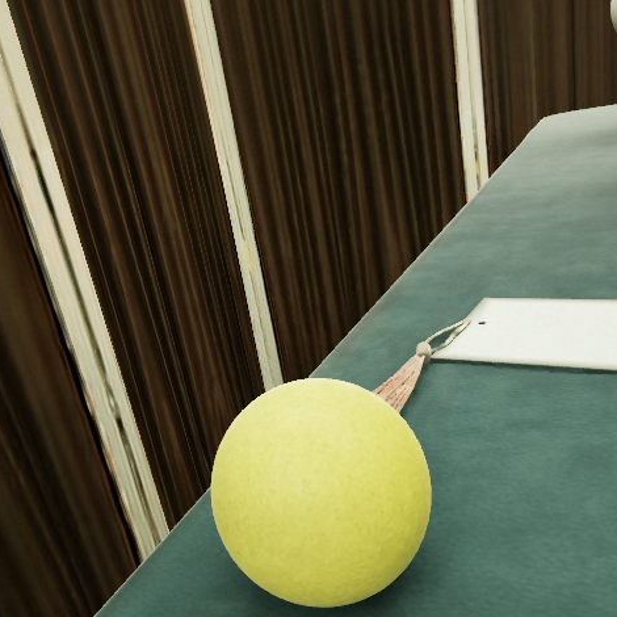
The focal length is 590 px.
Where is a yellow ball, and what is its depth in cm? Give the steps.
Pixel: (293, 479)
Edges: (320, 378), (320, 607)
Size in pixels = 607 - 378 = 229 px
True size ≈ 4.9 cm
Depth = focal length · true size / size in pixels = 590 · 4.9 / 229 = 12.6 cm
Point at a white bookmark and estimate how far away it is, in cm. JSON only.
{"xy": [569, 334], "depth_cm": 24.9}
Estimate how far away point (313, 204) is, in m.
1.25
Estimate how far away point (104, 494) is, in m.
0.70
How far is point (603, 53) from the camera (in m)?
1.34
